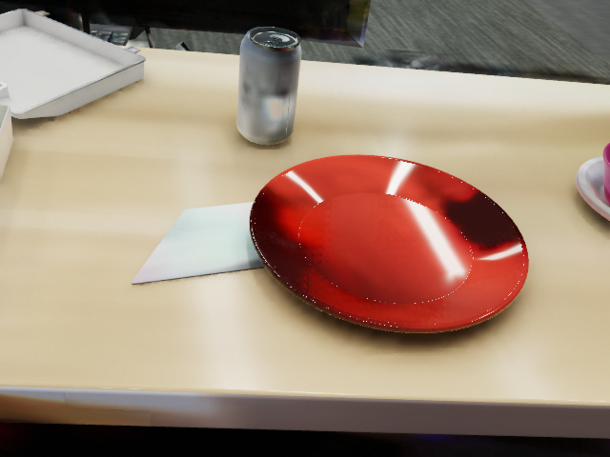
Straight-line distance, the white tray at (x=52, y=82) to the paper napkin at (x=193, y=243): 35.5 cm.
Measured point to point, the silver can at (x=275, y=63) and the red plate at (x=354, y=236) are 20.3 cm apart.
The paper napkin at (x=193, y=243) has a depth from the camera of 62.4 cm.
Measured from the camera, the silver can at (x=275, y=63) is 71.1 cm away.
